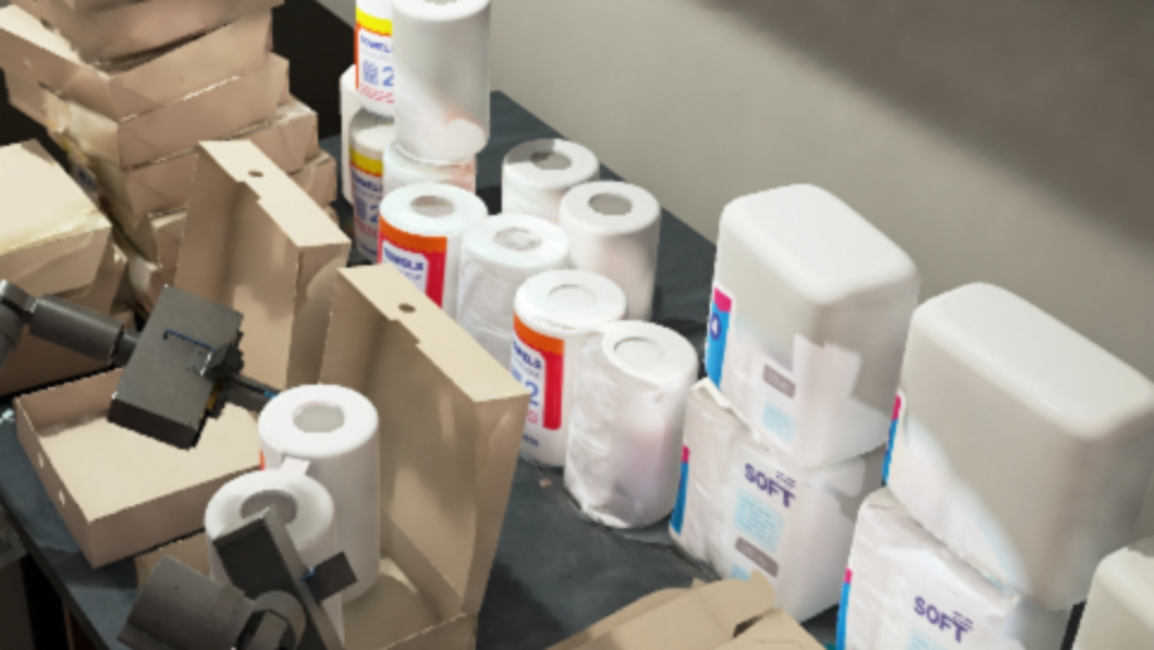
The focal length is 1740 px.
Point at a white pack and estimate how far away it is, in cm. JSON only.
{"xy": [992, 417], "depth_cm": 136.7}
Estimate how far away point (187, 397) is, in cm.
162.5
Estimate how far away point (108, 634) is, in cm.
166.5
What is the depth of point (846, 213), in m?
1.540
